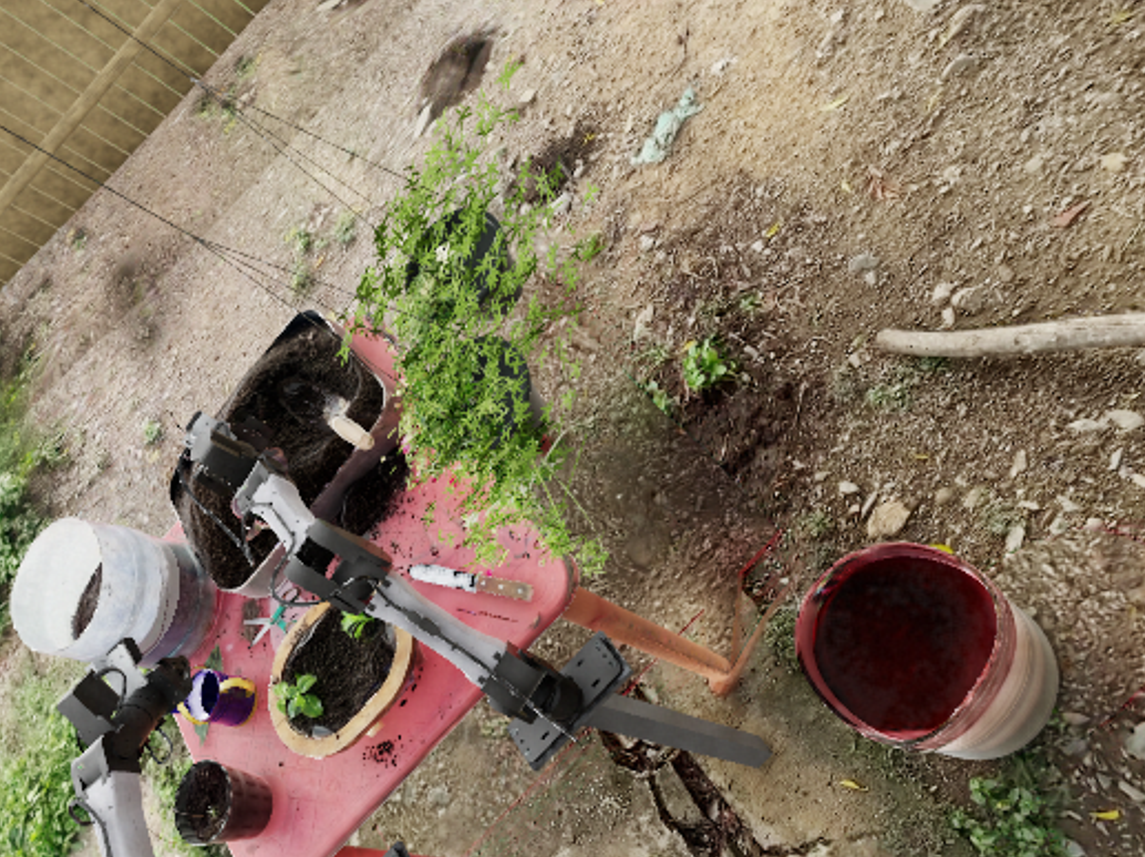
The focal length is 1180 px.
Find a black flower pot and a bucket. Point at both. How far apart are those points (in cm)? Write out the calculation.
Black flower pot: at (202, 798), depth ~ 195.3 cm
Bucket: at (898, 680), depth ~ 182.4 cm
Difference in the image plane ~ 113.3 cm
Depth difference = 195.3 - 182.4 = 12.9 cm
Total distance = sqrt(difference in the image plane**2 + depth difference**2) = sqrt(113.3**2 + 12.9**2) = 114.0 cm
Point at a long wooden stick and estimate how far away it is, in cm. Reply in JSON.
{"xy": [935, 342], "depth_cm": 225.6}
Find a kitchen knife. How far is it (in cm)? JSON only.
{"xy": [528, 592], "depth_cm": 181.0}
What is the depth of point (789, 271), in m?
2.571
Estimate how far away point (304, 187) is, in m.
3.737
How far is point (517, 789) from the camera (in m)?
2.515
